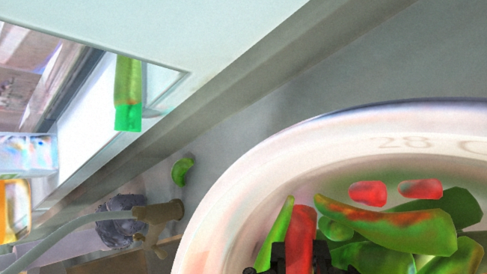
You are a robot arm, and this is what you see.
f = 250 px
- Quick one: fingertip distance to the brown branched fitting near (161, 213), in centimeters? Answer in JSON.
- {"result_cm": 21.2}
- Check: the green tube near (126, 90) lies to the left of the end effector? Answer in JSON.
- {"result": true}
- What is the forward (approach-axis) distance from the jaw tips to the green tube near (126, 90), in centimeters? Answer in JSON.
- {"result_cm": 9.8}
